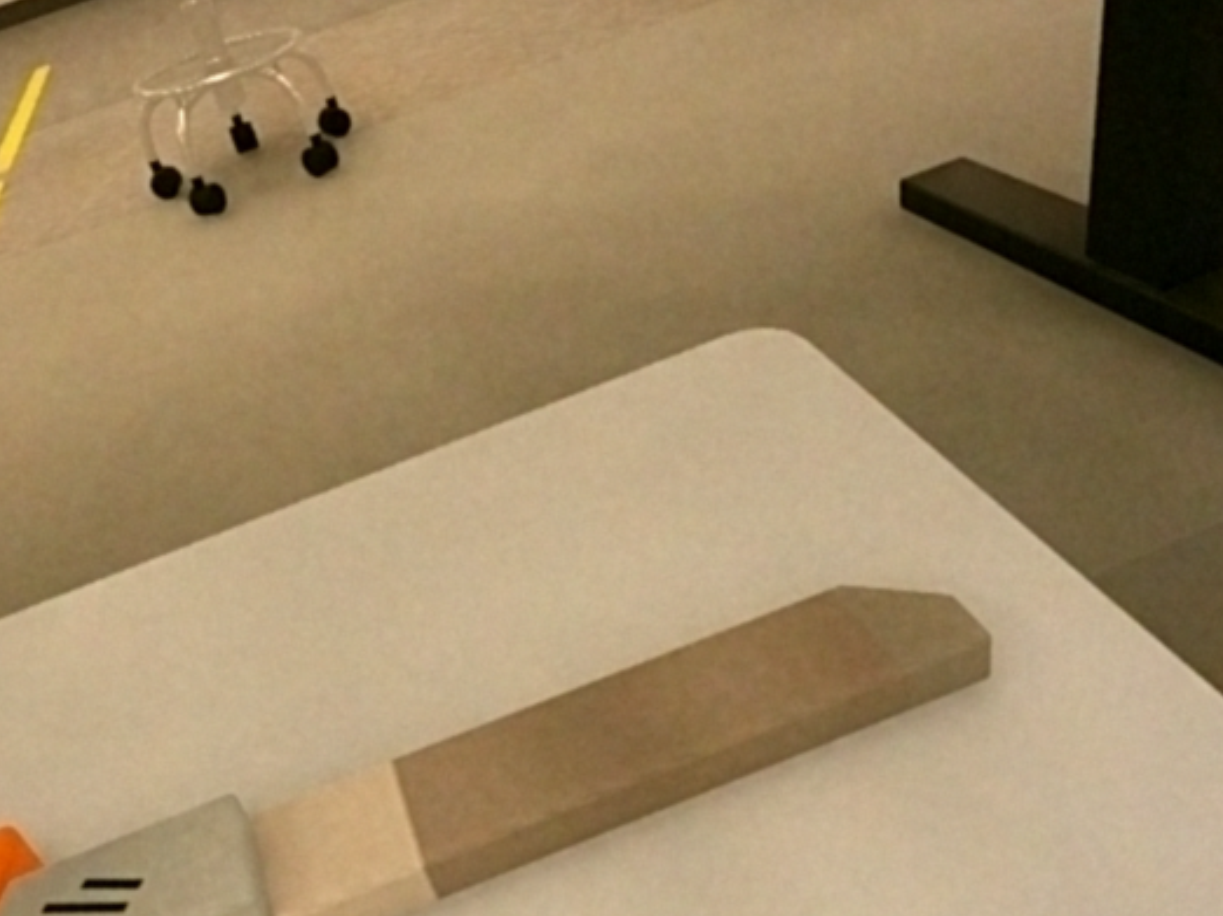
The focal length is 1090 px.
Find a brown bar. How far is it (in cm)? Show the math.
Pixel: (540, 757)
Edge pixels: (267, 888), (965, 609)
Apparent size = sqrt((965 - 267)^2 + (888 - 609)^2) = 752 px
True size ≈ 24.9 cm
Depth = focal length * true size / apparent size = 1090 * 24.9 / 752 = 36.1 cm
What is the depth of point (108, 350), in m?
1.304
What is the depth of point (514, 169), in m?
1.430
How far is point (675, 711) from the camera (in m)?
0.365
